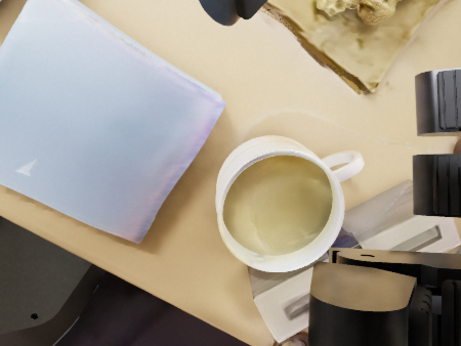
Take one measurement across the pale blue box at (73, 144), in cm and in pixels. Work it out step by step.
Real size ≈ 12.7 cm
Endpoints: (41, 202), (133, 40)
Apparent size = √((133 − 41)² + (202 − 40)²) = 186 px
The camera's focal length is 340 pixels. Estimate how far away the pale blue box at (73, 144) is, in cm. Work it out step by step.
Distance = focal length × real size ÷ apparent size = 340 × 12.7 ÷ 186 = 23.2 cm
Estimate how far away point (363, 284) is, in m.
0.05
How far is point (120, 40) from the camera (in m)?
0.21
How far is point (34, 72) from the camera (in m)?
0.21
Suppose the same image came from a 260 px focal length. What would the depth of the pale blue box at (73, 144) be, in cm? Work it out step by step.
Distance = focal length × real size ÷ apparent size = 260 × 12.7 ÷ 186 = 17.8 cm
